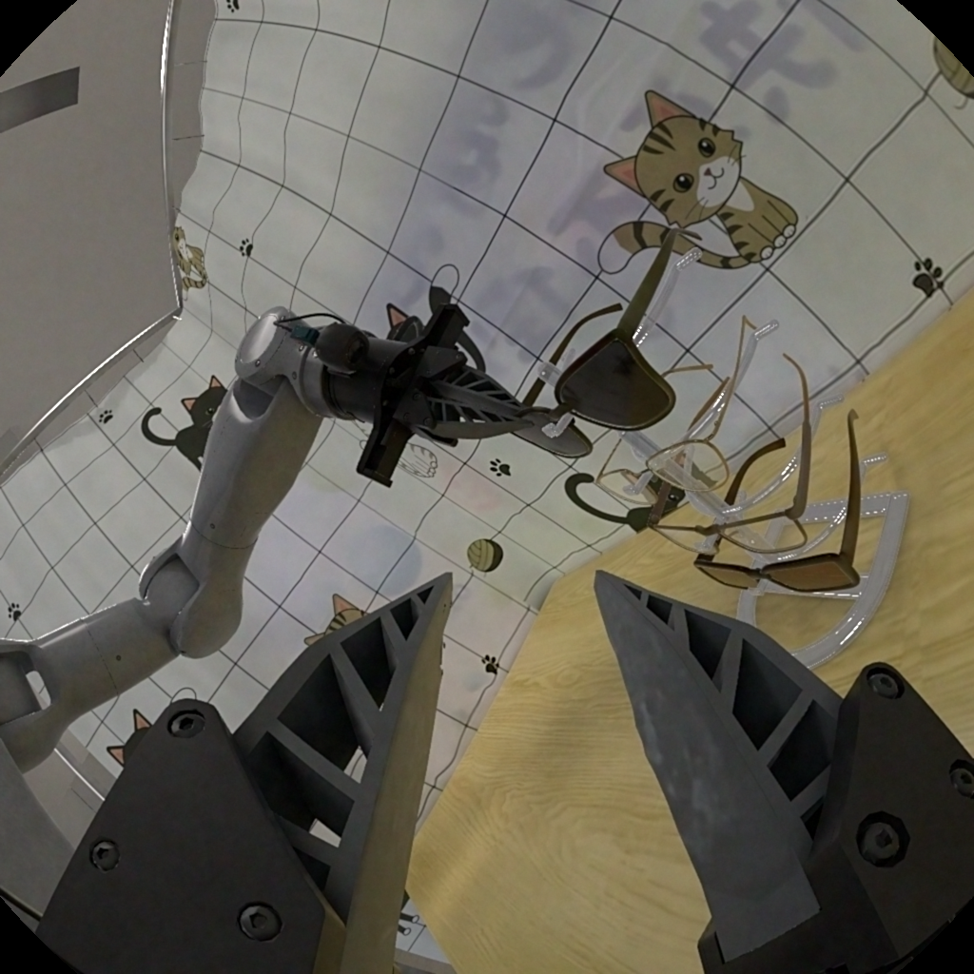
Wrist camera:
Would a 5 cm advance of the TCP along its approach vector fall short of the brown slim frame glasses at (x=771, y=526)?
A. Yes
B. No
A
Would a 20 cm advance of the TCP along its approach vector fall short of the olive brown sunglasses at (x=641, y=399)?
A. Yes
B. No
B
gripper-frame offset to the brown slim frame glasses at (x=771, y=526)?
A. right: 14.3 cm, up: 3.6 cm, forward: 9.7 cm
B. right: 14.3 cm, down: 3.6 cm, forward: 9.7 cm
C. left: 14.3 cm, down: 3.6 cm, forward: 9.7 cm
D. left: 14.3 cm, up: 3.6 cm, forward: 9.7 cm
B
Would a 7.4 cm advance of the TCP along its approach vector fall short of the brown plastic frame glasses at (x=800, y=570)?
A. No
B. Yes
B
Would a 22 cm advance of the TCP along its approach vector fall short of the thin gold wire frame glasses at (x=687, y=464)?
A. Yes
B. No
B
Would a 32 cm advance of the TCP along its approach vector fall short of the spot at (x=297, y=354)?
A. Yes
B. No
B
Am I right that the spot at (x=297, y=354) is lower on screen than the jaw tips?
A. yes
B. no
B
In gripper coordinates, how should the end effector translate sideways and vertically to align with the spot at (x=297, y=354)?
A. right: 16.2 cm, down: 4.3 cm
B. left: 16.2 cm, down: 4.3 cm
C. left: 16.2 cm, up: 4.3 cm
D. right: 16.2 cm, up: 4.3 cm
C
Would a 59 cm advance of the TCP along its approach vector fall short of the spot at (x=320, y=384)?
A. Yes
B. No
B
